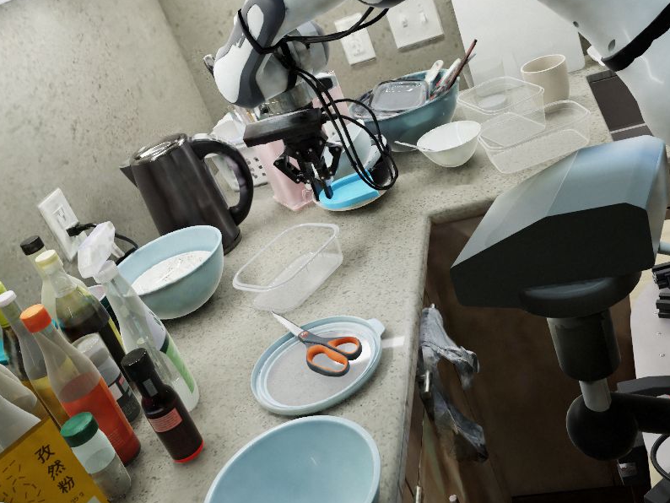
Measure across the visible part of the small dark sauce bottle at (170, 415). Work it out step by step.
Actual span ~ 4.6 cm
Edge pixels: (152, 427), (185, 407)
Span in the image = sqrt((185 - 152)**2 + (427 - 407)**2) = 39 px
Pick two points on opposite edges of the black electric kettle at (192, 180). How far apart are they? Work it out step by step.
Actual span ~ 24.5 cm
Edge pixels: (165, 135), (230, 243)
Span in the image = sqrt((230 - 165)**2 + (243 - 135)**2) = 126 px
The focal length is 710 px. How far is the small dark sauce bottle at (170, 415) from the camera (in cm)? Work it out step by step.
Distance = focal length * actual span / span in the image = 710 * 4.6 / 39 = 83.7 cm
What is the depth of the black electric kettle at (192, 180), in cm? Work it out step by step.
Distance = focal length * actual span / span in the image = 710 * 24.5 / 126 = 138.1 cm
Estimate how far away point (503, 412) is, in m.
1.483
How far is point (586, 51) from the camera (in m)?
1.697
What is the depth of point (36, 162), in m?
1.252
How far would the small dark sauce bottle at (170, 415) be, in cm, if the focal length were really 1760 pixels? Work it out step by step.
Distance = focal length * actual span / span in the image = 1760 * 4.6 / 39 = 207.6 cm
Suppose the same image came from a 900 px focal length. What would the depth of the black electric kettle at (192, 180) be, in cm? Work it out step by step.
Distance = focal length * actual span / span in the image = 900 * 24.5 / 126 = 175.0 cm
